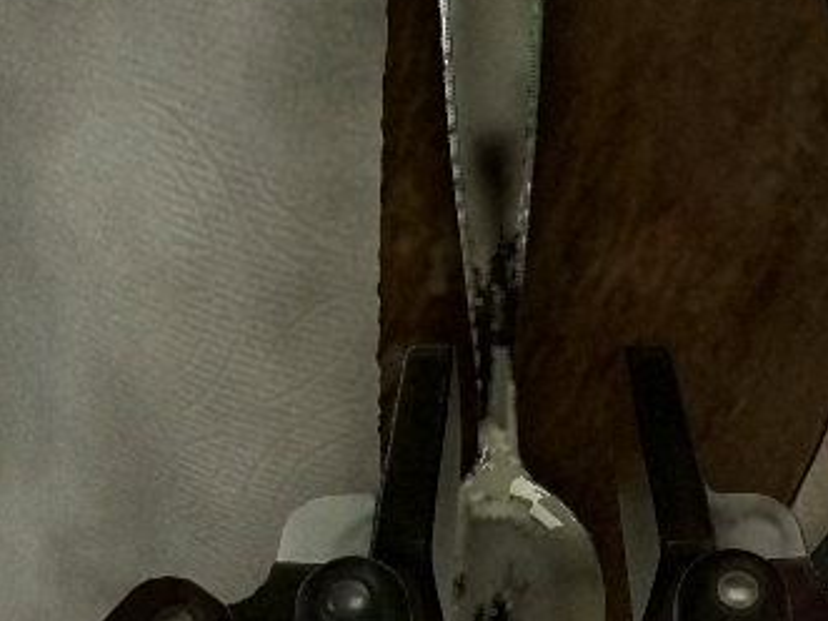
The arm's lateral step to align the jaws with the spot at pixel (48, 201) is eighty-five millimetres to the left.
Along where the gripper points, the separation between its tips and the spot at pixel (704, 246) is eighteen millimetres.
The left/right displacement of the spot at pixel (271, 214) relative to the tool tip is forty-one millimetres to the left.
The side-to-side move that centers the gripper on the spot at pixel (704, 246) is twenty-eight millimetres to the right.
